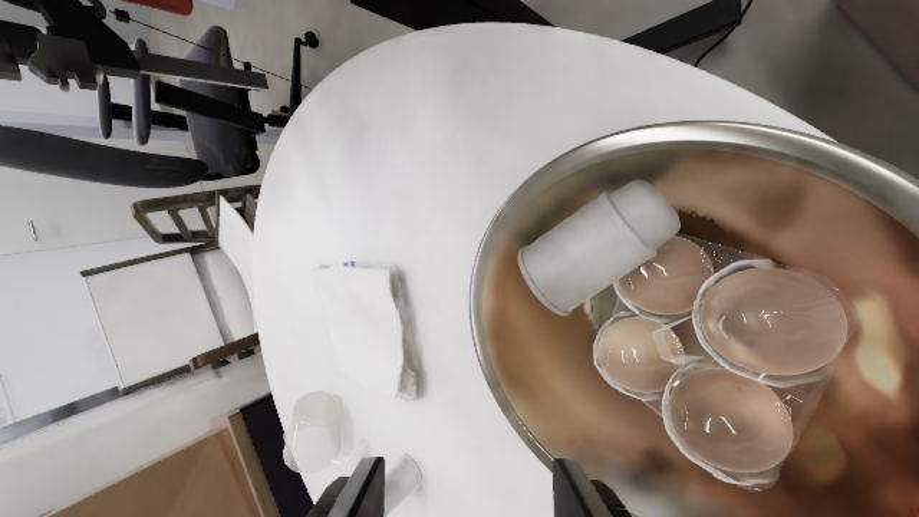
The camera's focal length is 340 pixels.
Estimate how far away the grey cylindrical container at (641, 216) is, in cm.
14.8
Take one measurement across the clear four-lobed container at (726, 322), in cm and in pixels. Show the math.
True span ≈ 8.4 cm
Opposite edges: (669, 434), (760, 256)
Span in the image = √((760 − 669)² + (434 − 256)²) = 200 px
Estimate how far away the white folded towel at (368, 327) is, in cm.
38.0
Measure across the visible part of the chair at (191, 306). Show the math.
True span ≈ 55.6 cm
Opposite edges: (161, 196), (209, 371)
Span in the image = √((209 − 161)² + (371 − 196)²) = 181 px
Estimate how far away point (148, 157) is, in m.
1.00
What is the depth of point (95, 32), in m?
0.28
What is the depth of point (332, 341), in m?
0.45
